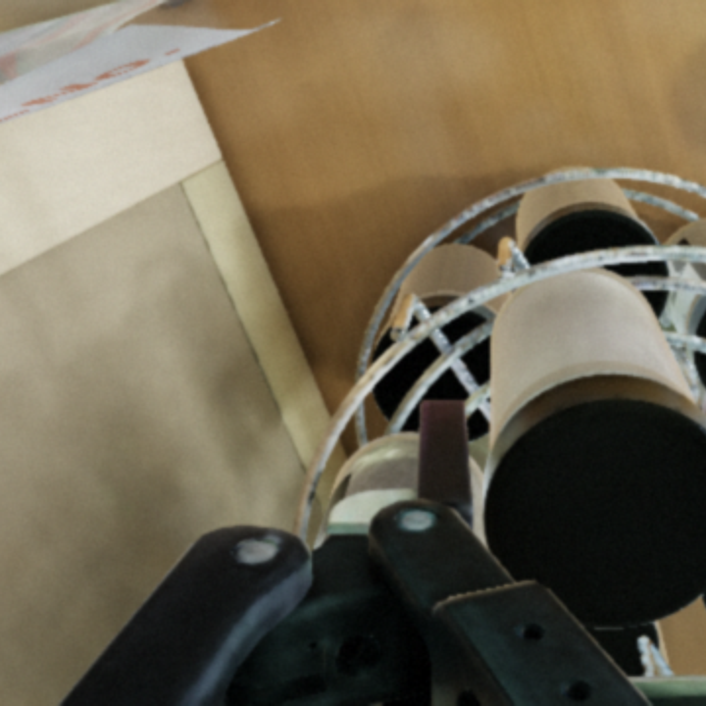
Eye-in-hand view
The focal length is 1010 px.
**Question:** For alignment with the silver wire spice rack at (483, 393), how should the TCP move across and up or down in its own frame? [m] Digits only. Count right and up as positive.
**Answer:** (-0.020, -0.024)

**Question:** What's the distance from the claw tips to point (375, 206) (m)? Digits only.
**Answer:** 0.241

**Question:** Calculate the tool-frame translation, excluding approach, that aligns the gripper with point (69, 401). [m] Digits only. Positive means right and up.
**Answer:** (-0.122, -0.021)

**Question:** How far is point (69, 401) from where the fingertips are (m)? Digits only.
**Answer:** 0.147

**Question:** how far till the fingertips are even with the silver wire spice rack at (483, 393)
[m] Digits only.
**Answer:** 0.088

